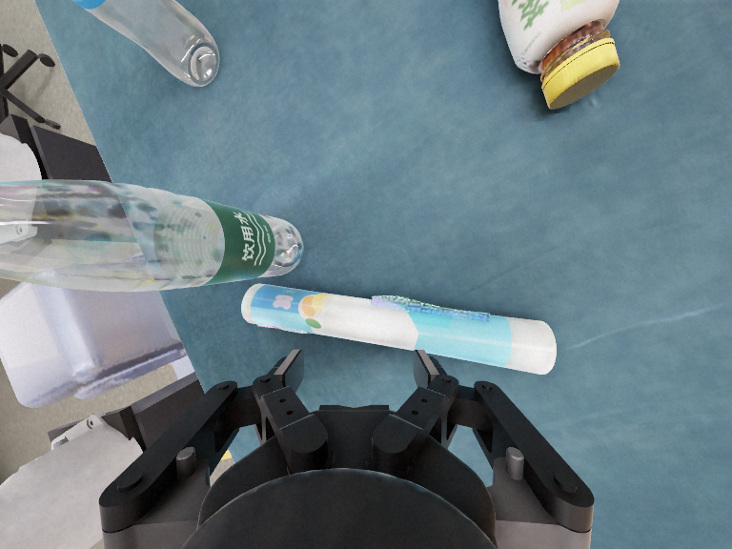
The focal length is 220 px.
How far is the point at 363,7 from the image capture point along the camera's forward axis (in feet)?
0.76

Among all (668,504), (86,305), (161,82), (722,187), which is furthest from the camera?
(86,305)

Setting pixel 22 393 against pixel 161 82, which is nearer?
pixel 161 82

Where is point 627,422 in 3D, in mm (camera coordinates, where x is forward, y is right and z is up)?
(208, 242, -137)

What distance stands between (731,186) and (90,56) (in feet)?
2.44

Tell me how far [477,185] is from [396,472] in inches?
9.25

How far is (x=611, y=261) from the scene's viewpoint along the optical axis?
20.1 cm

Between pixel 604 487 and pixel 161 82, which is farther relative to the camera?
pixel 161 82

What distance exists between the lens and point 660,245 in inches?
7.55

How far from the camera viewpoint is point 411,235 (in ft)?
0.79

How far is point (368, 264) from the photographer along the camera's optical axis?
0.830 feet

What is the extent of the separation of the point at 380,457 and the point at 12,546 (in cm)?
50.0

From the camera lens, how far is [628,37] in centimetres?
18.5

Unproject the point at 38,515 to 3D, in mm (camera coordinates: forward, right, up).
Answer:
(269, -392, -288)

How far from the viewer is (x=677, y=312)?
0.19 metres

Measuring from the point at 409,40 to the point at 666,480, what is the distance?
480 mm

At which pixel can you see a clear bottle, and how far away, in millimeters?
[56, 237], 90 millimeters

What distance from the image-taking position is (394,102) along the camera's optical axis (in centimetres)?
23.2
